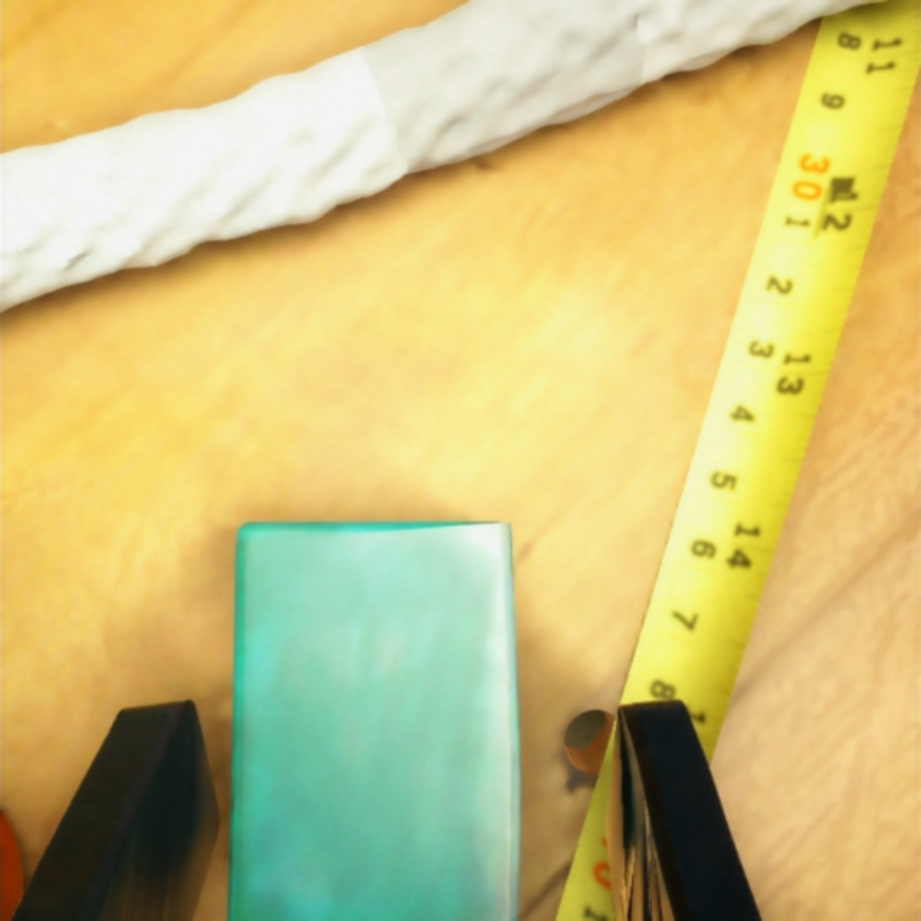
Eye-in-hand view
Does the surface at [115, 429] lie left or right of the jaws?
left
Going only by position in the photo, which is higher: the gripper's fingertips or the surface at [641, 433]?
the surface at [641, 433]
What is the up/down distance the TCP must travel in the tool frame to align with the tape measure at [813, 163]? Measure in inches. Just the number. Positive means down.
-2.1
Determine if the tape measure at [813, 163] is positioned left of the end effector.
no
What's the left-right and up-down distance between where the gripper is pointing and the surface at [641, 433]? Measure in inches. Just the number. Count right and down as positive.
(1.2, -0.8)
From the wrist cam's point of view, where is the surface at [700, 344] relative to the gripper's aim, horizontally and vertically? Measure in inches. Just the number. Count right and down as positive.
(1.6, -1.2)
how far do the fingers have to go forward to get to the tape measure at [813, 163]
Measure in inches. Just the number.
2.5
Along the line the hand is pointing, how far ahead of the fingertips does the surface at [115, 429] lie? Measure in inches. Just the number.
1.5
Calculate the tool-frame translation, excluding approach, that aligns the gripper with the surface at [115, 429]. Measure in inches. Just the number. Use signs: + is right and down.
(-1.7, -0.8)
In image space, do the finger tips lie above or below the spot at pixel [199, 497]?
below
